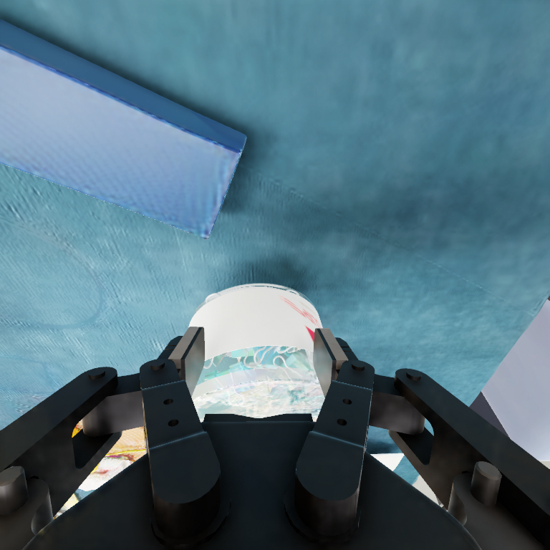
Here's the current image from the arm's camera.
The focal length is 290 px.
**does the blue long box at (137, 134) exceed 200 mm in distance from the camera
Answer yes or no.**
No

**Is pixel (113, 84) nearer the camera than pixel (349, 387), or is it the reverse?**
The closer one is pixel (349, 387).

**Please verify whether the lens is less than 44 mm from pixel (68, 437). Answer yes or no.**
No

**how about pixel (240, 430), is it farther than 60 mm from the camera
Answer yes or no.**
Yes

**Please compare pixel (490, 420) and pixel (140, 191) and say which is nearer to the camera.**
Pixel (140, 191).

**Distance from pixel (68, 437) to pixel (126, 156)?**
Estimated: 117 mm.

**Tell me the distance from the viewpoint to pixel (126, 156).**
It's 138 mm away.

